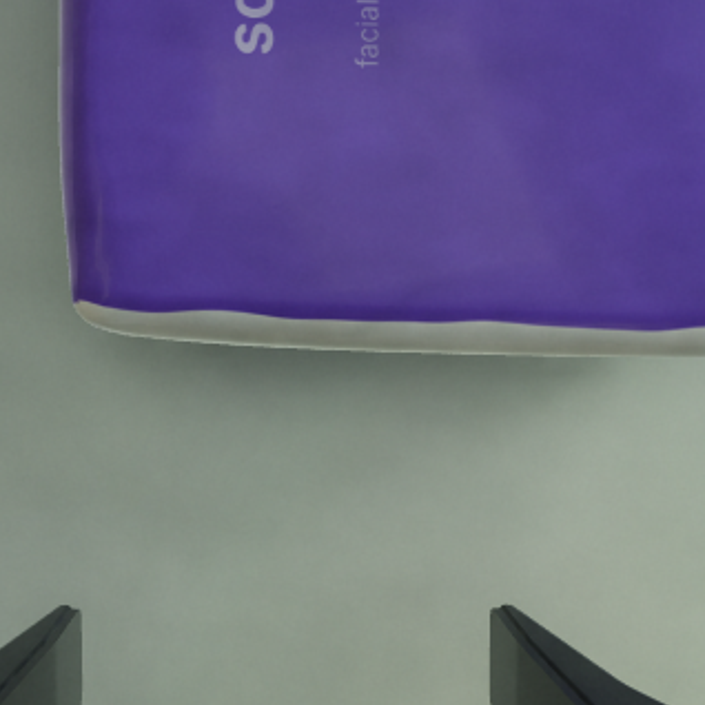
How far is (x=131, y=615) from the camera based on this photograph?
0.19 m

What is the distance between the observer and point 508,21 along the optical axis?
132 millimetres

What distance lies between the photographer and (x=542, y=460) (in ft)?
0.63

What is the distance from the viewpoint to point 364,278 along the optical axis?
0.433 feet

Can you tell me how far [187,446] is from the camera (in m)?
0.19

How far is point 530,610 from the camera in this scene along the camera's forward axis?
0.19 meters

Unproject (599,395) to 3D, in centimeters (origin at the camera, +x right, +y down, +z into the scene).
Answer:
(4.7, 0.8, 19.3)

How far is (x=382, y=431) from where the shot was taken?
0.628 ft

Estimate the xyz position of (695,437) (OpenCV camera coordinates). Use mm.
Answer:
(65, 17, 194)

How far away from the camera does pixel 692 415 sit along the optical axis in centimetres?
19.4

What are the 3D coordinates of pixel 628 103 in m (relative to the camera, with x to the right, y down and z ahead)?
(0.036, -0.032, 0.133)

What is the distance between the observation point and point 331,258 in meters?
0.13
